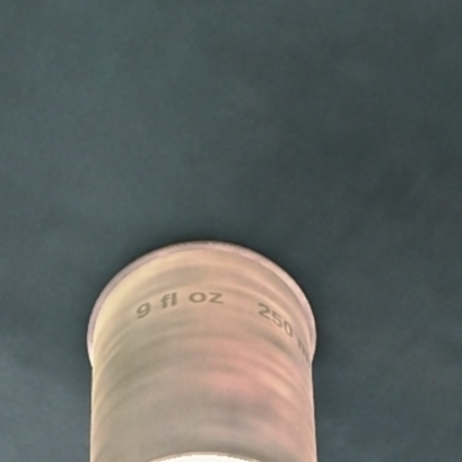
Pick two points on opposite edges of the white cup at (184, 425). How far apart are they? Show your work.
Actual size ~ 5.6 cm
Opposite edges: (91, 427), (313, 424)
Size in pixels = sqrt((313 - 91)**2 + (427 - 424)**2) = 222 px
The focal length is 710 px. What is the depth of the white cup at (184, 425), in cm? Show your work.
Depth = focal length * actual size / size in pixels = 710 * 5.6 / 222 = 17.9 cm
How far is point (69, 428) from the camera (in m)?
0.253
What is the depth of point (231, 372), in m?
0.171
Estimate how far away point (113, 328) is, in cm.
20.3
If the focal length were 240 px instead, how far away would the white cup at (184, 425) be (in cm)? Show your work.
Depth = focal length * actual size / size in pixels = 240 * 5.6 / 222 = 6.1 cm
